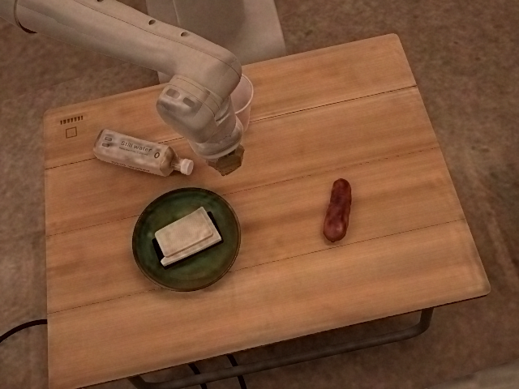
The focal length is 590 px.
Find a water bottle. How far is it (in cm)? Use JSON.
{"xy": [144, 160], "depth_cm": 118.0}
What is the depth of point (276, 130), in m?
1.236
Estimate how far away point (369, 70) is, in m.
1.274
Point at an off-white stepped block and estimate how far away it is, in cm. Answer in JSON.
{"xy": [198, 232], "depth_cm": 108.2}
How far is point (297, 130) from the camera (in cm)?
123.0
